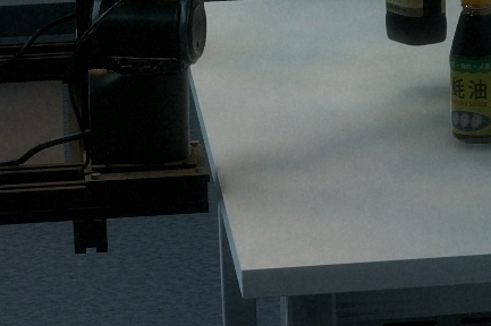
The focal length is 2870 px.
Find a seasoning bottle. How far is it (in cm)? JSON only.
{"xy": [474, 74], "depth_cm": 272.1}
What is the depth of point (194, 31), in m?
2.593
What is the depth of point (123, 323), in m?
4.782
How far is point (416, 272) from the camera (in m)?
2.362
